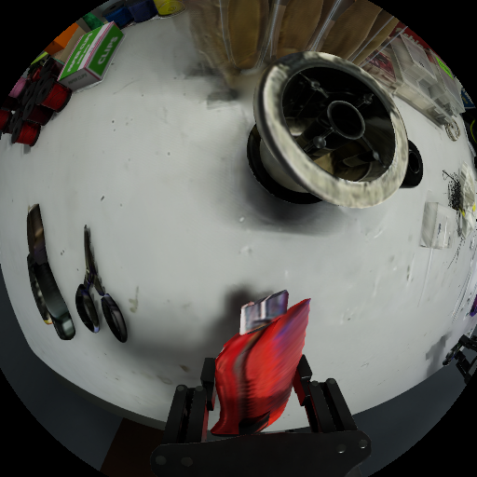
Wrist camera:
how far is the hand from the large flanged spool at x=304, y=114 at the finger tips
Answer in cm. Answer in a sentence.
The gap from the gripper tips to the large flanged spool at x=304, y=114 is around 17.0 centimetres.
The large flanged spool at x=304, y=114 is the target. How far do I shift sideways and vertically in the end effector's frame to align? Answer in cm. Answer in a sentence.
The in-plane displacement from the gripper axis to the large flanged spool at x=304, y=114 amounts to 3.3 centimetres right and 16.3 centimetres up.
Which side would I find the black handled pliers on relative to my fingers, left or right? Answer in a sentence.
To grasp the black handled pliers, the jaws have to slide left.
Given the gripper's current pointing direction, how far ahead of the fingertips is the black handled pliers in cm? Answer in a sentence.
Along the gripper's pointing direction, the black handled pliers lie ahead of the fingertips by 3.0 centimetres.
